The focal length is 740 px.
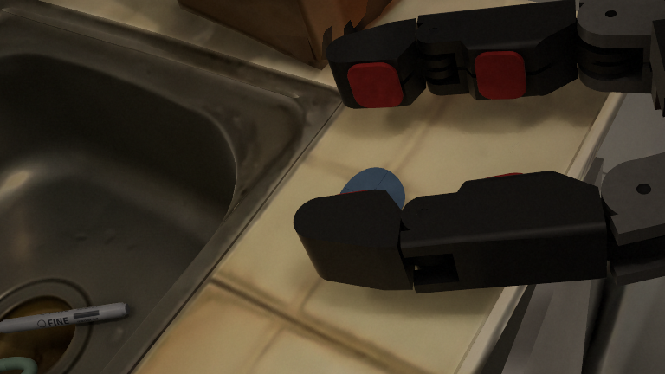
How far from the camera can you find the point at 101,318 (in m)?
0.601

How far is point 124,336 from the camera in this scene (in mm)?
593

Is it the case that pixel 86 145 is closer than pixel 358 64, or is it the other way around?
pixel 358 64

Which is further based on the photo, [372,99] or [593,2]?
[372,99]

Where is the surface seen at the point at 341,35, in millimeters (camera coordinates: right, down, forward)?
(7, -109, 532)

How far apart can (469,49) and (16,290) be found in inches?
18.16

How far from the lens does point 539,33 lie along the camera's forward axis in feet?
1.308

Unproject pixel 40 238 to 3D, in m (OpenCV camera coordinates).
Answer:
(-0.269, 0.047, 0.681)

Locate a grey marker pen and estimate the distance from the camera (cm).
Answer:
(35, 320), 60.7 cm

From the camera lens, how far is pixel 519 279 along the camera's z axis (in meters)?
0.344

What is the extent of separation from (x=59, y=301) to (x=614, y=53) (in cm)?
48.9

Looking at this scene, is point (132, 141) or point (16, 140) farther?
point (16, 140)

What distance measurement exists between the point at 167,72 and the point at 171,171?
10.3 cm

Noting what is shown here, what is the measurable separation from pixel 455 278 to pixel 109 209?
425 millimetres

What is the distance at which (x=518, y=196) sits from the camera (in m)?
0.333

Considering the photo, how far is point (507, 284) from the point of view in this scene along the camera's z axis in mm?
349

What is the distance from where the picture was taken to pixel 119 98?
612 mm

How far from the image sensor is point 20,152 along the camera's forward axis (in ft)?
2.344
